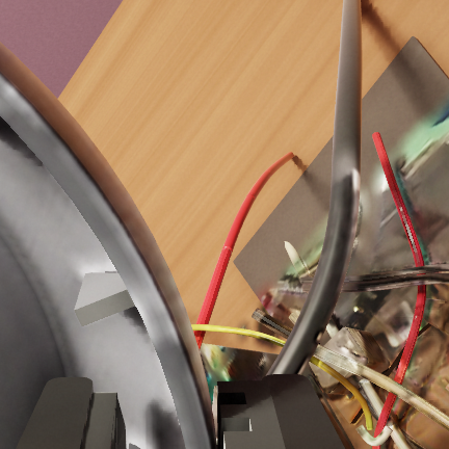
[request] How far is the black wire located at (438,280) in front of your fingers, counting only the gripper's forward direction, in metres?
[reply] 0.225 m
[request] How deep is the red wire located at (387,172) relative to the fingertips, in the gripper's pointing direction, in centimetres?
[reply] 27.6 cm
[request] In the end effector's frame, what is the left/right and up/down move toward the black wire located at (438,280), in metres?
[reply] Right: 0.097 m, down: 0.059 m
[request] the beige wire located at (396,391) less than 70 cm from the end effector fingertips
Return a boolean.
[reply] True
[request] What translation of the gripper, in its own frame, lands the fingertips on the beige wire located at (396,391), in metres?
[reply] Right: 0.089 m, down: 0.111 m, forward: 0.239 m
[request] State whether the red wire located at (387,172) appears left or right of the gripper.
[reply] Right
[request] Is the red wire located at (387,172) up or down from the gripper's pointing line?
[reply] Down
